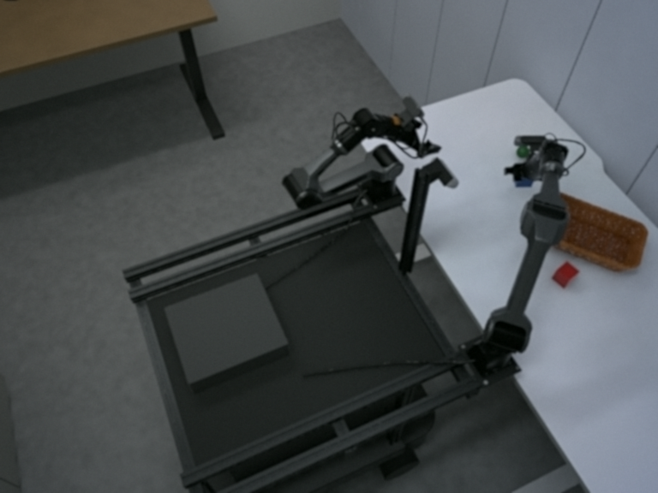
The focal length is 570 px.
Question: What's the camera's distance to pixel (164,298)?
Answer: 1.57 m

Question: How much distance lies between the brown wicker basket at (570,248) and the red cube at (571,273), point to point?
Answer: 0.08 m

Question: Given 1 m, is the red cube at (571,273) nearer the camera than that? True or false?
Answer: false

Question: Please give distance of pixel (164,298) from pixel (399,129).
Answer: 0.79 m

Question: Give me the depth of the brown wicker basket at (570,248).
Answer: 1.64 m

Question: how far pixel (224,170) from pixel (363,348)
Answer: 1.68 m

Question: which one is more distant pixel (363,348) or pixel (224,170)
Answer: pixel (224,170)

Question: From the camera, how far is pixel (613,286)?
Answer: 1.63 m

